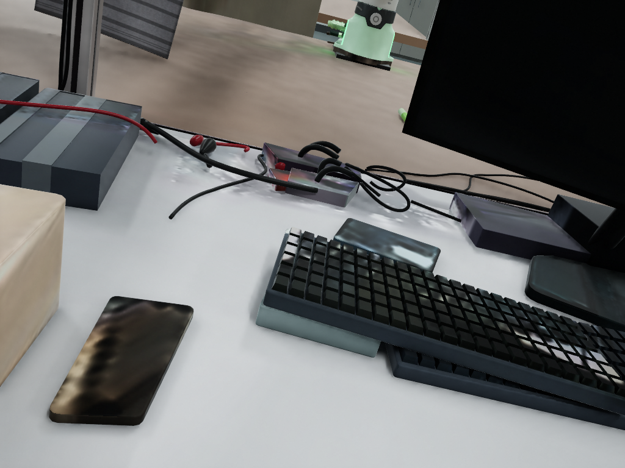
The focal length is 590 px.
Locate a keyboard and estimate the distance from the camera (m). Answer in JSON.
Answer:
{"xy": [338, 284], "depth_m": 0.510}

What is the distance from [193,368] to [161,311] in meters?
0.06

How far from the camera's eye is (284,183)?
747 mm

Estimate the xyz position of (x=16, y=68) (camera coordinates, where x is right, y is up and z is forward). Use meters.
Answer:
(-0.471, 0.263, 0.941)

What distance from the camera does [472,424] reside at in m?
0.46

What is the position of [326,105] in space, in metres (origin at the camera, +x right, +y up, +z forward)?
(0.028, 0.266, 1.218)

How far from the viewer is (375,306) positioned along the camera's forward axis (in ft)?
1.62

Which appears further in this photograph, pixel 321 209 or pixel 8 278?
pixel 321 209

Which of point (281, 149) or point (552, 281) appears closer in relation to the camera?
point (552, 281)

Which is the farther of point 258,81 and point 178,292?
point 258,81

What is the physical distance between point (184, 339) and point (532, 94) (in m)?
0.41

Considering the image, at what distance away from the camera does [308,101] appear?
120.9 centimetres

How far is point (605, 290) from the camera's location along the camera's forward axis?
71.0 centimetres

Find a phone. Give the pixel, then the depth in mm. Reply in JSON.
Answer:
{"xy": [98, 386], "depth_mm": 386}

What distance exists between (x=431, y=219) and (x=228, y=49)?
0.88m

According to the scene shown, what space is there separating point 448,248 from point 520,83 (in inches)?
8.93

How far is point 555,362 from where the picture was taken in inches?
19.12

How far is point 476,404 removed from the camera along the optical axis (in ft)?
1.58

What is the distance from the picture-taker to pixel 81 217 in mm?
588
